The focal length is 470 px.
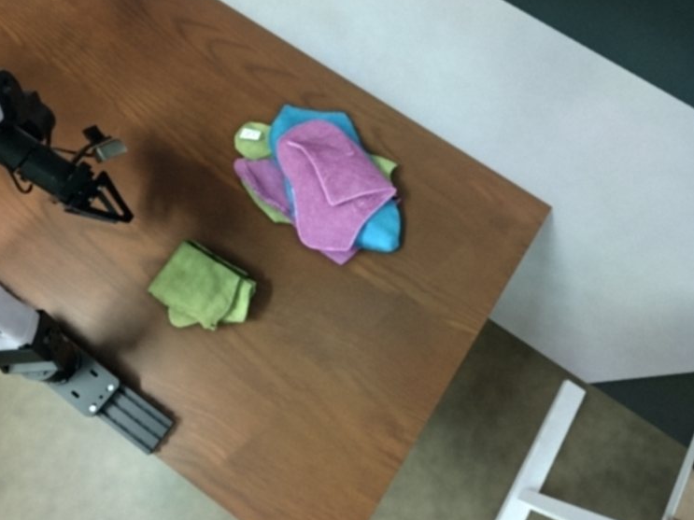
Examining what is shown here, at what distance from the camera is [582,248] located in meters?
1.023

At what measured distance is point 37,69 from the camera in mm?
975

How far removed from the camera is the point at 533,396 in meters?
1.579

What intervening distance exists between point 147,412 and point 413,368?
0.455 meters

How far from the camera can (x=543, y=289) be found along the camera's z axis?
49.87 inches

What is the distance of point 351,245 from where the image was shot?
2.958ft

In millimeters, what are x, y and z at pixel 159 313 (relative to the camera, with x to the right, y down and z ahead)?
(-333, 94, 841)

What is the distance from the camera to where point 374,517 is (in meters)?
1.432

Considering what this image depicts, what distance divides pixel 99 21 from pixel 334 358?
34.45 inches

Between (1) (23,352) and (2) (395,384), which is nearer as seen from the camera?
(1) (23,352)

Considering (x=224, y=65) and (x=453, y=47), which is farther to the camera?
(x=224, y=65)

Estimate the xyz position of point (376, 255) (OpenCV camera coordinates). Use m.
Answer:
(0.057, -0.009, 0.905)

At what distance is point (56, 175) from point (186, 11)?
56.6cm

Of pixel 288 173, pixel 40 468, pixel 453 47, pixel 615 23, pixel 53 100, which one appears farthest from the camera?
pixel 40 468

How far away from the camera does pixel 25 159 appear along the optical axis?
2.189 feet

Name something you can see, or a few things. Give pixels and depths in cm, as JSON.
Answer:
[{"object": "purple cloth", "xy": [331, 186], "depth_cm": 85.2}, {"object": "folded green cloth", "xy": [199, 292], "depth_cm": 80.7}]

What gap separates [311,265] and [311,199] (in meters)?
0.124

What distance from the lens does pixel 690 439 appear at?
1.492 metres
